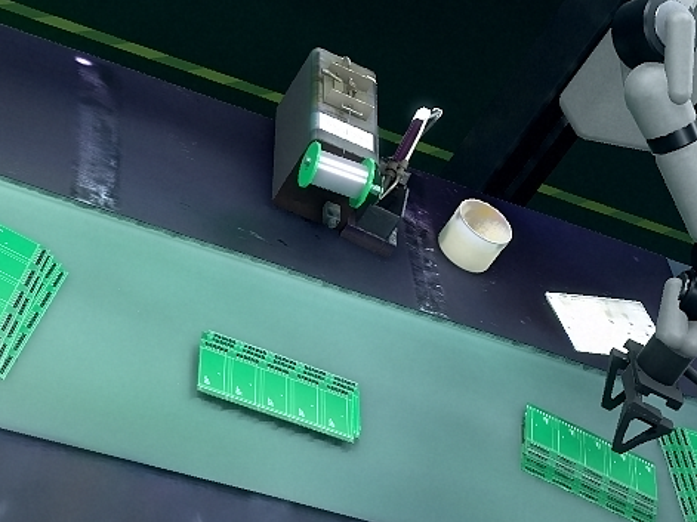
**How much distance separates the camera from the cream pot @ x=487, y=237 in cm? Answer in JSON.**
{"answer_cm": 221}

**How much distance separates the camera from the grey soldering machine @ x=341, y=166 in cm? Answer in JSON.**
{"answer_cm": 194}

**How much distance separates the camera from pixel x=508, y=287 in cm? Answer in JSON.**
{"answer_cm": 219}

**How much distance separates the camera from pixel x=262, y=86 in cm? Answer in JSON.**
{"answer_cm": 365}

